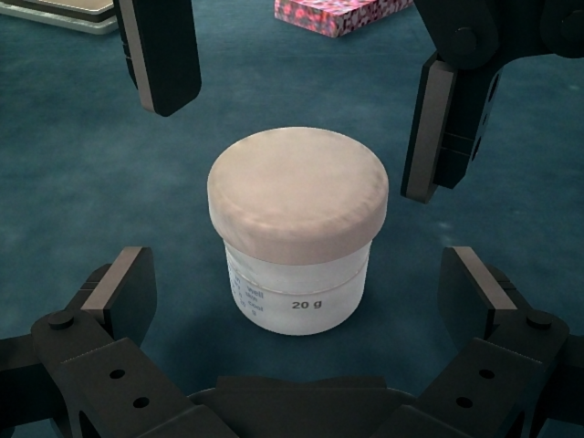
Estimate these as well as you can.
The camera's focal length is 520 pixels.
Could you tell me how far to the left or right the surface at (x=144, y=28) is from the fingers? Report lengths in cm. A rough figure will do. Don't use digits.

Left by four centimetres

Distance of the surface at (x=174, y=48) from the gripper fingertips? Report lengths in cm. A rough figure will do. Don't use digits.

Eight centimetres

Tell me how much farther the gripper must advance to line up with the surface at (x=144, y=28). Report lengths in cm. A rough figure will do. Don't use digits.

One centimetre

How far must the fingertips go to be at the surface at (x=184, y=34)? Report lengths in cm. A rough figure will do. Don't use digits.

Eight centimetres

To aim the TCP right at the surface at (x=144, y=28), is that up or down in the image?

Up

